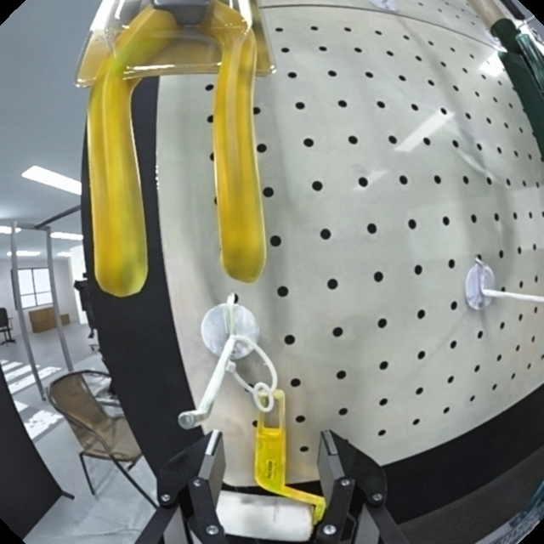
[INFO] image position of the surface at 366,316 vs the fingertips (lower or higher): higher
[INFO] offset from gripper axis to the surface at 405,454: right: 109 mm, then down: 49 mm
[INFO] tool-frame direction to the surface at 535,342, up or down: up
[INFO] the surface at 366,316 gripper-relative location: right: 57 mm, then up: 72 mm, then forward: 27 mm
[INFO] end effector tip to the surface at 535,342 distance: 259 mm
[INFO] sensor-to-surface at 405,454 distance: 148 mm
